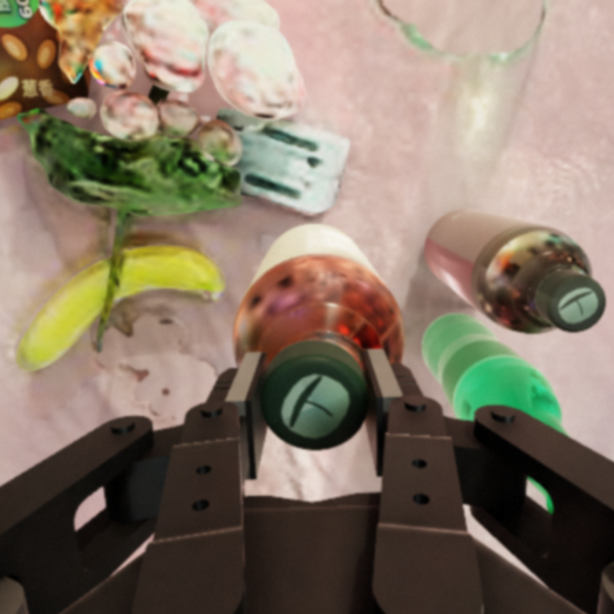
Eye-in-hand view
**how much behind the brown bottle at (496, 258) is the flower bouquet at (206, 183)
Report lengths in inches. A rough figure will do. Write numbers in words.**
four inches

**the camera and the spot at pixel (111, 67) less than 9.4 inches apart?**
nope

**What is the Euclidean distance between the brown bottle at (496, 258) and the flower bouquet at (206, 183)? Report lengths in inches. A rough figure will do. Write numbers in words.**
eight inches

